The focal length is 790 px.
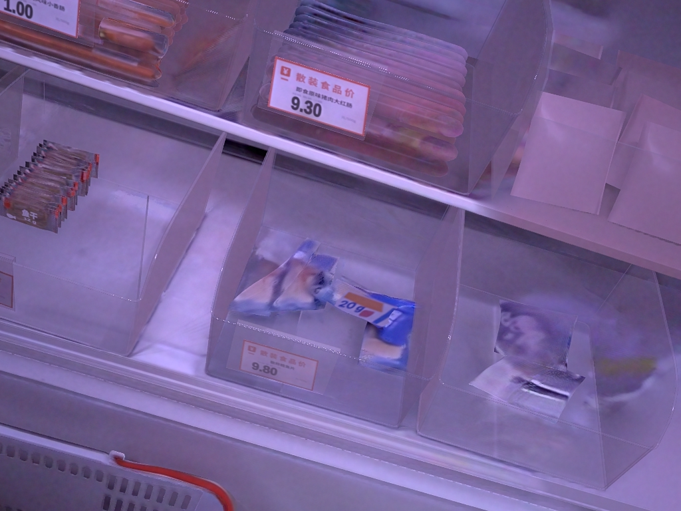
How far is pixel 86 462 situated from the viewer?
3.113ft

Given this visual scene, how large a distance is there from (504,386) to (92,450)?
498 millimetres

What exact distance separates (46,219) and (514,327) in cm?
58.2

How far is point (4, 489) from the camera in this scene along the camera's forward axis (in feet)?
3.259

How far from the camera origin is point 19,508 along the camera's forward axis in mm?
1010

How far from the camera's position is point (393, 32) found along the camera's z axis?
0.827 metres

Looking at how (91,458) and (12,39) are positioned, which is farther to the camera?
(91,458)

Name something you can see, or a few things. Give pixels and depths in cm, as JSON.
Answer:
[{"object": "sachet", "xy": [298, 293], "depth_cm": 96.0}]

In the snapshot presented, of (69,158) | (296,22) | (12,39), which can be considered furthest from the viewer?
(69,158)

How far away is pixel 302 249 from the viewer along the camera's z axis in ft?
3.363

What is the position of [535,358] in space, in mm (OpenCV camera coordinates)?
(237, 126, 961)

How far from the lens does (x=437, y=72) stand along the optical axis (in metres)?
0.786

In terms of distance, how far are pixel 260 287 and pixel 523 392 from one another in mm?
334

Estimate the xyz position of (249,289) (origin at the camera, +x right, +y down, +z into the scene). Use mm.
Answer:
(-110, 41, 945)

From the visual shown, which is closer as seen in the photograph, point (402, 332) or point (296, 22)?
point (296, 22)

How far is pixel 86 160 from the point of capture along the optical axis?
1017 millimetres

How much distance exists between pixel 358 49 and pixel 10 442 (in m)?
0.617

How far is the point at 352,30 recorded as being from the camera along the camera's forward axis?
0.811m
